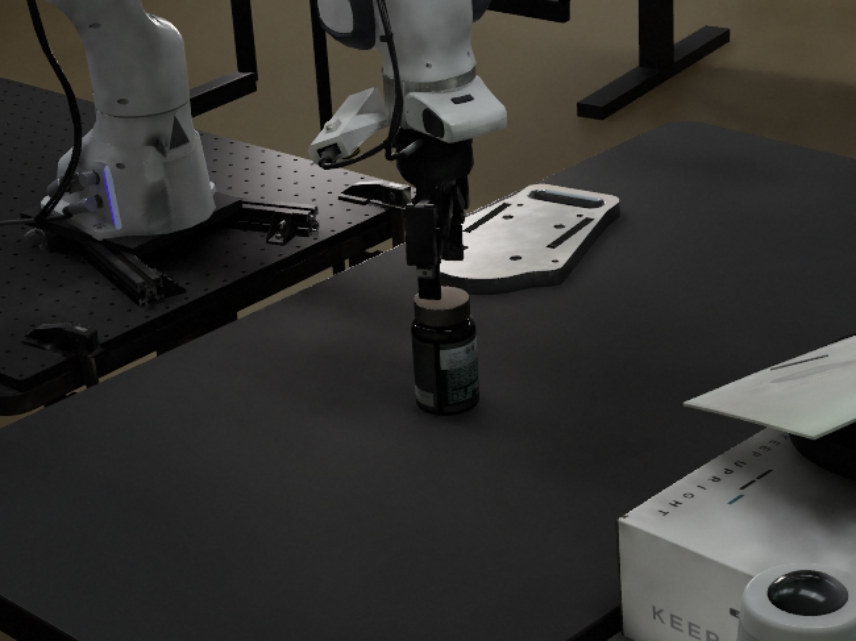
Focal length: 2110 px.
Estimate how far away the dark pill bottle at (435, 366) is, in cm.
211.0
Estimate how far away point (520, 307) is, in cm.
231.0
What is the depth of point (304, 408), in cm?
213.1
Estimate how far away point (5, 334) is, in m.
2.325
